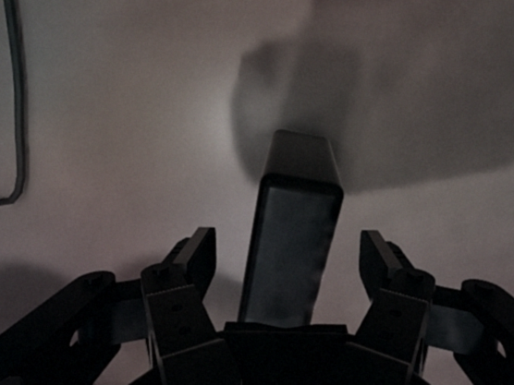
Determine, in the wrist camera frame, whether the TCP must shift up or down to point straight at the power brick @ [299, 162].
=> up
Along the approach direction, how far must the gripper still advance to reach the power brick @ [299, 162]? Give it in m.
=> roughly 0.028 m
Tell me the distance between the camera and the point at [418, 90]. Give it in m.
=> roughly 0.224 m
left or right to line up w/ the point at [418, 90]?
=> right
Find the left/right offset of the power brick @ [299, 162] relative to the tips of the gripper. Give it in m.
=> right by 0.006 m
